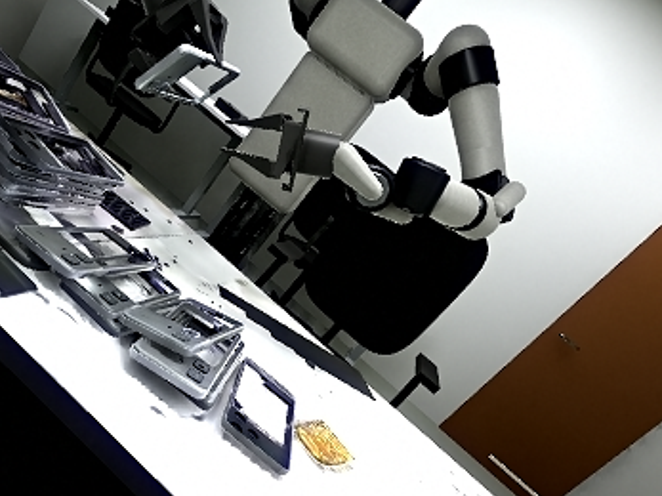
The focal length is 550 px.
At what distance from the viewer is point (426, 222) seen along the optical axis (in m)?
2.019

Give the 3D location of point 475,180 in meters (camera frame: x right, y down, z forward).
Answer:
(0.224, -0.102, 0.983)

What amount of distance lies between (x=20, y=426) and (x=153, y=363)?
2.985ft

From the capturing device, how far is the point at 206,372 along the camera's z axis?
50.5 cm

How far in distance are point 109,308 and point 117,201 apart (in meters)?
0.364

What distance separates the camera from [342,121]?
3.754 ft

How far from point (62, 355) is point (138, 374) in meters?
0.079

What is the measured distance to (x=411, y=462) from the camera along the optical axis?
0.794 meters

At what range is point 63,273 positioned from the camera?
486 mm

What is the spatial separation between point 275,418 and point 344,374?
317 mm

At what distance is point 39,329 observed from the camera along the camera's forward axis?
0.422 m

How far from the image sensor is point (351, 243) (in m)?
2.022

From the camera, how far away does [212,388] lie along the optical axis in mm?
510

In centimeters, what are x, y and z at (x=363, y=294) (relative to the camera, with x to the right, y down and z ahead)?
(10.4, 17.3, 200.7)

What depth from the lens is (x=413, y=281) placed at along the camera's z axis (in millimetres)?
2005

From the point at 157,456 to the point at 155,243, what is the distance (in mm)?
454

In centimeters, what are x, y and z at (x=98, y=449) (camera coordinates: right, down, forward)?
(-17.8, 15.5, 38.3)

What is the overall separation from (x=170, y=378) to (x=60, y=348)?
10.2cm
